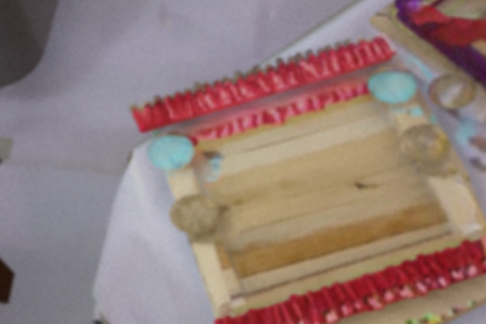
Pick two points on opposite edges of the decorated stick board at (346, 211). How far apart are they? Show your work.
Actual size: about 12.1 cm
Edges: (198, 269), (464, 166)
Size in pixels = sqrt((464 - 198)^2 + (269 - 166)^2) = 285 px
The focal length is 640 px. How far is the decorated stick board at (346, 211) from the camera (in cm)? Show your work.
Distance from the camera = focal length * actual size / size in pixels = 640 * 12.1 / 285 = 27.2 cm
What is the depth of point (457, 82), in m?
0.279
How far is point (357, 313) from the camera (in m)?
0.250
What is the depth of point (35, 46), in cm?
60.5
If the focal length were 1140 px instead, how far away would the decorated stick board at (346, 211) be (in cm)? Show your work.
Distance from the camera = focal length * actual size / size in pixels = 1140 * 12.1 / 285 = 48.4 cm
